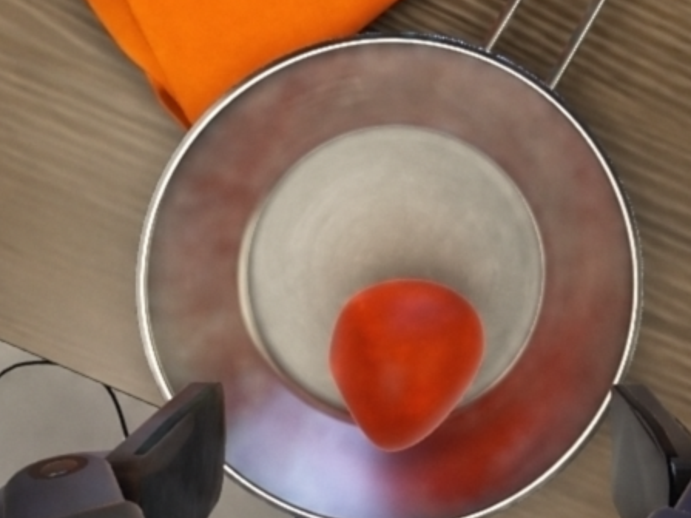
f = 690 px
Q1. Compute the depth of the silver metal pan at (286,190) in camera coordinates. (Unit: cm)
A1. 21.1 centimeters

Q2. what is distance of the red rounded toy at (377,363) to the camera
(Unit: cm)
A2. 17.3 centimeters

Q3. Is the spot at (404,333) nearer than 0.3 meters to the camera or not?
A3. yes

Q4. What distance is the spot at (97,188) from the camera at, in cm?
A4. 22.1 centimeters

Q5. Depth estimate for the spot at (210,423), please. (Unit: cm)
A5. 13.2 centimeters

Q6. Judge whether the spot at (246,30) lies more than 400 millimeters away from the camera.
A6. no

